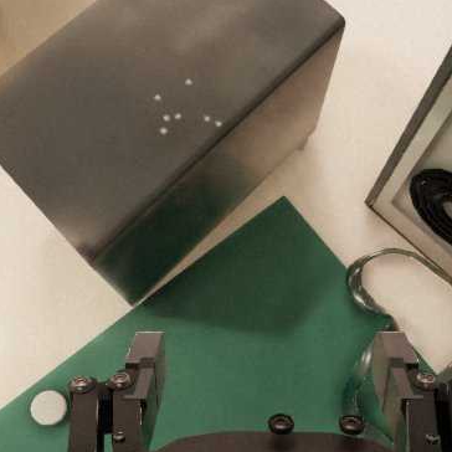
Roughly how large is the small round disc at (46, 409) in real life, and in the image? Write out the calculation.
Real span ≈ 2.0 cm
Edges: (36, 420), (61, 395)
Span in pixels = sqrt((61 - 36)^2 + (420 - 395)^2) = 35 px
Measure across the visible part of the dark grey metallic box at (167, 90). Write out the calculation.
Real span ≈ 13.6 cm
Edges: (86, 8), (259, 184)
Span in pixels = sqrt((259 - 86)^2 + (184 - 8)^2) = 247 px
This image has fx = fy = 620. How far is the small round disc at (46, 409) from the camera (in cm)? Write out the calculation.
Depth = focal length * real span / span in pixels = 620 * 2.0 / 35 = 35.4 cm
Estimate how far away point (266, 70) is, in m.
0.297
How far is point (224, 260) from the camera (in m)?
0.392
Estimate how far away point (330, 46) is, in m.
0.319
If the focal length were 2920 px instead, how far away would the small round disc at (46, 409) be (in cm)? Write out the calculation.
Depth = focal length * real span / span in pixels = 2920 * 2.0 / 35 = 166.9 cm
